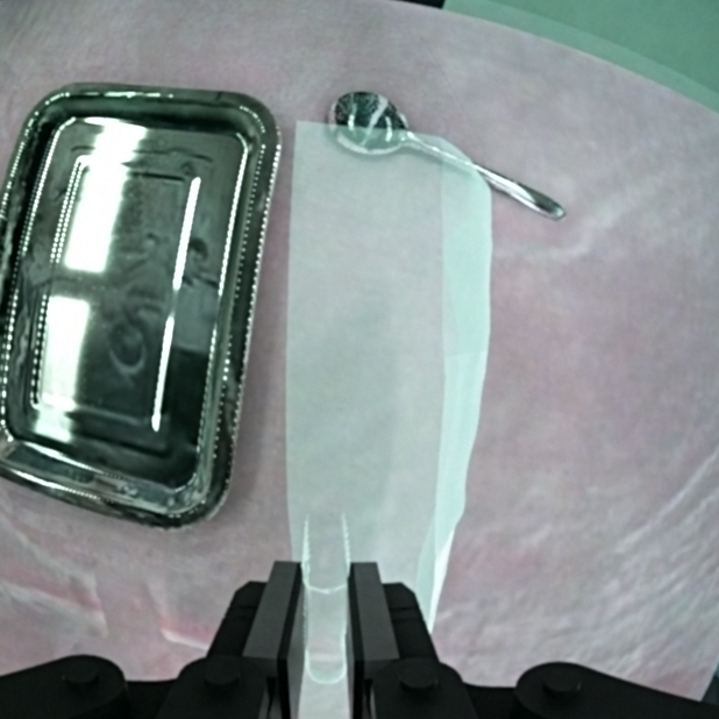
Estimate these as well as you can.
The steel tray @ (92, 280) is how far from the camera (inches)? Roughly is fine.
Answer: Close to 9 in.
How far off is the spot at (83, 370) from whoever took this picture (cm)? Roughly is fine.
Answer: 24 cm.
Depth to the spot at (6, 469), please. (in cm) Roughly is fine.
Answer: 22 cm, roughly.
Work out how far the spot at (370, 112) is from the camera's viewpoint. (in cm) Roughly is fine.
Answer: 25 cm.
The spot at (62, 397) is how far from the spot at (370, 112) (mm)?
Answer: Estimated: 261 mm.
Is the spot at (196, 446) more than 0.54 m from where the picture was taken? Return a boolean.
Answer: false
